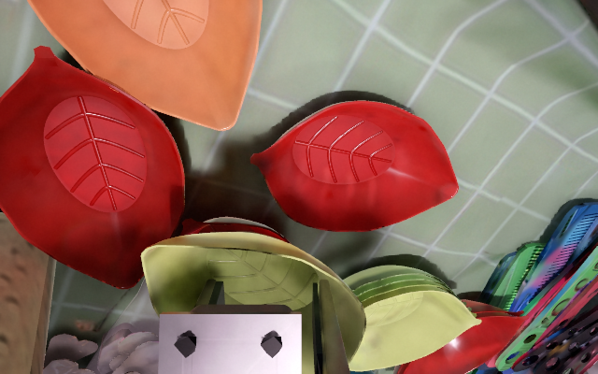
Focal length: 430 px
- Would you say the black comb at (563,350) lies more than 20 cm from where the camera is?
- yes
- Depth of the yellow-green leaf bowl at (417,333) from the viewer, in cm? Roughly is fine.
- 29 cm
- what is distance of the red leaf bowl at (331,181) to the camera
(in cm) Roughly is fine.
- 23 cm
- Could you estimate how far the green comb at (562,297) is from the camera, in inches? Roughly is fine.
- 13 in
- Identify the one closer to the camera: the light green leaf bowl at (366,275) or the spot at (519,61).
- the spot at (519,61)
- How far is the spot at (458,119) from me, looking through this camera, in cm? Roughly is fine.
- 24 cm
